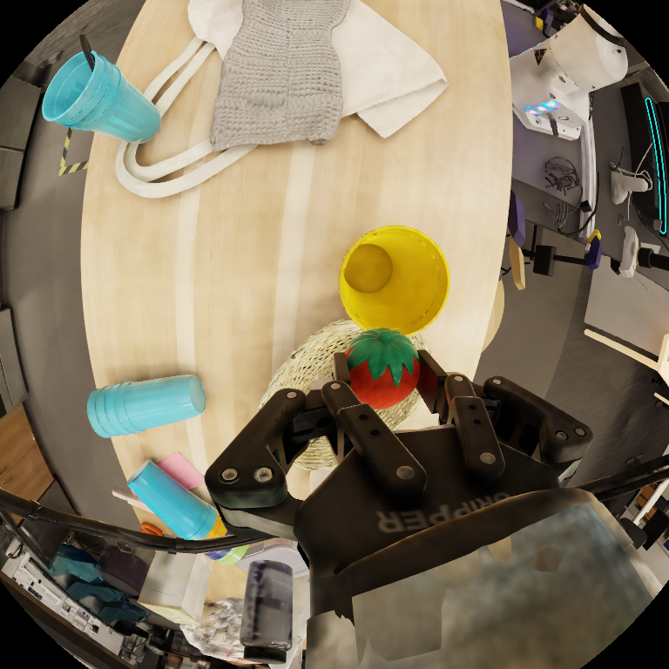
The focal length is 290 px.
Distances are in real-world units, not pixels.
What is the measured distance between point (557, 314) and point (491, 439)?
190.4 centimetres

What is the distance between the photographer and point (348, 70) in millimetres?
236

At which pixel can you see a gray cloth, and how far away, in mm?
(278, 102), 237 mm

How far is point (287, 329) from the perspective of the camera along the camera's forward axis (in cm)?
34.2

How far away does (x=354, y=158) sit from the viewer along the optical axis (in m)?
0.283

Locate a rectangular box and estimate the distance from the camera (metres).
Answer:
(185, 598), 0.303 metres

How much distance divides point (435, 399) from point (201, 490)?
48.2cm

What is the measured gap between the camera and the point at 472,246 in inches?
12.68

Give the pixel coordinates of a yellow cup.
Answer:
[397, 275]

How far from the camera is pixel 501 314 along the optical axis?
558mm

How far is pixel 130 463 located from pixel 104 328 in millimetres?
268

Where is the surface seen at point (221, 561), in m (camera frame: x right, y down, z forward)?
(-0.204, 0.410, 0.374)

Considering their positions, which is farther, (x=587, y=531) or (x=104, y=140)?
(x=104, y=140)

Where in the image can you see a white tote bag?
(408, 80)

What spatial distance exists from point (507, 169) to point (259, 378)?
1.434ft

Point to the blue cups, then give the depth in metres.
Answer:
(142,111), 0.195 metres

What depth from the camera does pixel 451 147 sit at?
0.281 m

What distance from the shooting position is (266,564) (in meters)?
0.391

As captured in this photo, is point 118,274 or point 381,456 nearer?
point 381,456

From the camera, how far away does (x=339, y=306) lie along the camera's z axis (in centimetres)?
33.7

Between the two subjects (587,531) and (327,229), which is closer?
(587,531)

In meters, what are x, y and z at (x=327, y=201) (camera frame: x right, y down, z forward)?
(-0.008, -0.149, 0.298)
